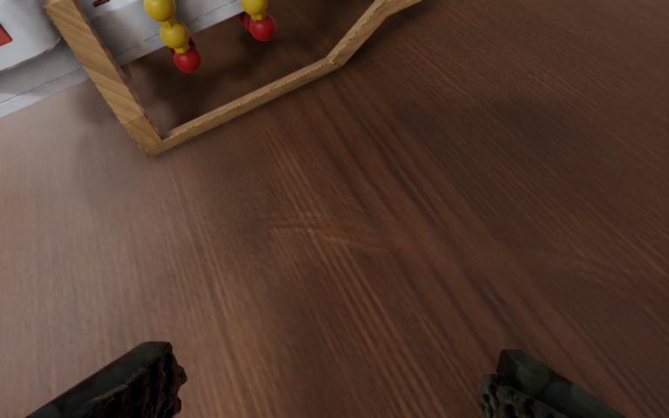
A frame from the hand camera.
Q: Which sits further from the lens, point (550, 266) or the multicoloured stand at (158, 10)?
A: Farther: the multicoloured stand at (158, 10)
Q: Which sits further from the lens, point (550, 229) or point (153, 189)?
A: Farther: point (153, 189)
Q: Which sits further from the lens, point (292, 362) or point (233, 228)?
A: Farther: point (233, 228)
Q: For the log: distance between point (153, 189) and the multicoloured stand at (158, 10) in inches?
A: About 3.1 in, straight-line.
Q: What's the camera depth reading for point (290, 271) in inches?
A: About 6.7 in from the camera.
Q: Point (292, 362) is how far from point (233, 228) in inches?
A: Straight line: 2.5 in.
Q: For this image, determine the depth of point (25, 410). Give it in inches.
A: Depth: 6.1 in.
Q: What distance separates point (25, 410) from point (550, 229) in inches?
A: Around 7.7 in, point to point.
